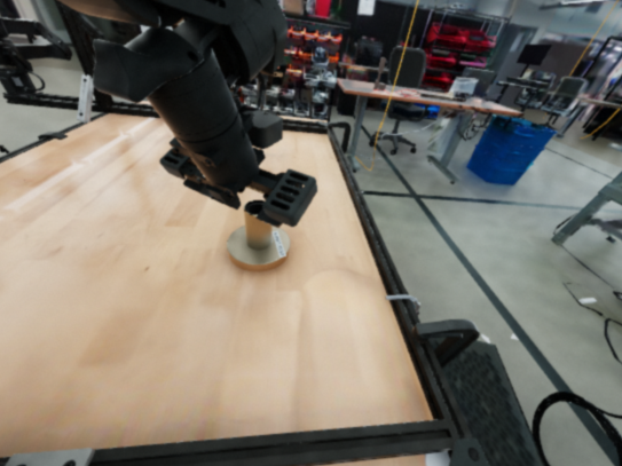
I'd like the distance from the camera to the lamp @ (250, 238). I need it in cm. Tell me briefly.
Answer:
Close to 34.4cm.
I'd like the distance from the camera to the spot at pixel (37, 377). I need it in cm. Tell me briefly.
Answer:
Close to 22.5cm.
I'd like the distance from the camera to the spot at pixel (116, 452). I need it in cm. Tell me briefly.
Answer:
Close to 17.9cm.
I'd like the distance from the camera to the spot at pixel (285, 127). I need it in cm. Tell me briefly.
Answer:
Close to 84.4cm.
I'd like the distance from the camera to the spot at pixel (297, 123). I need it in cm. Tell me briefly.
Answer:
Close to 88.6cm.
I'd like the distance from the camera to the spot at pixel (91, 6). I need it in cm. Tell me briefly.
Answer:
Close to 12.1cm.
